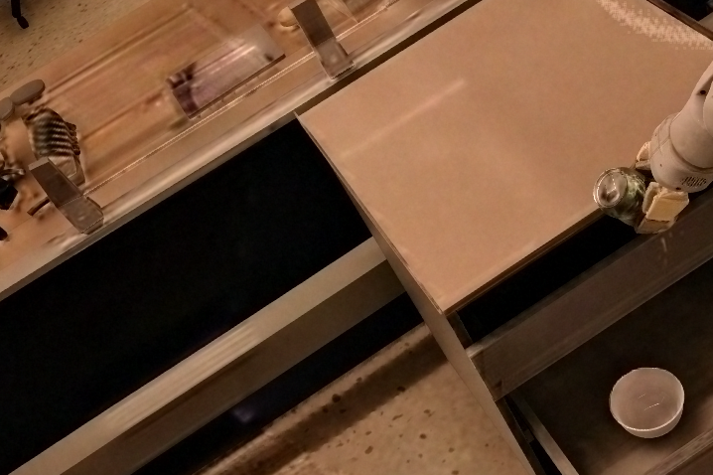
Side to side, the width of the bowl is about 13 centimetres.
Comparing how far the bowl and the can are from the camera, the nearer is the can.
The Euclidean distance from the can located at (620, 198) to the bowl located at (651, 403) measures 56 centimetres.
